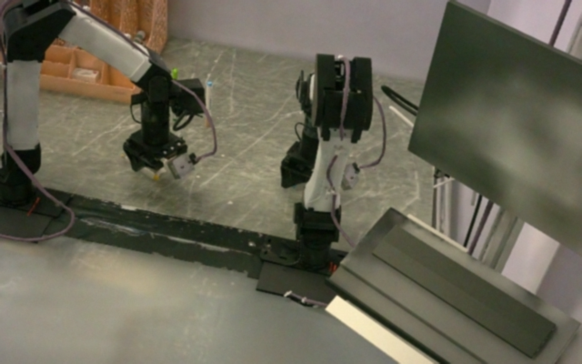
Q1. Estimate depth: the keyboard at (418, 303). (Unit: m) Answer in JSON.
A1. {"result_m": 0.94}

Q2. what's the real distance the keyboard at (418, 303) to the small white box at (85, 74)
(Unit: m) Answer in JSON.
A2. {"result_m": 1.15}

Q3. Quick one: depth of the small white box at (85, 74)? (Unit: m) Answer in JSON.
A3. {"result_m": 1.78}

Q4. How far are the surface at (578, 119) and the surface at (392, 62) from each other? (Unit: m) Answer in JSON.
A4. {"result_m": 1.29}

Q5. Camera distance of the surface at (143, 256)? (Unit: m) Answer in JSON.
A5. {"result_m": 1.40}

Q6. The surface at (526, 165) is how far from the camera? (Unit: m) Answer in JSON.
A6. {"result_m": 0.79}

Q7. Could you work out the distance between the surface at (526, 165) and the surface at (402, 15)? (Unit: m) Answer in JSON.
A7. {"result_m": 1.18}

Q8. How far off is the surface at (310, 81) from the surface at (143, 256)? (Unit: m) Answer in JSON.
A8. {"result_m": 0.46}

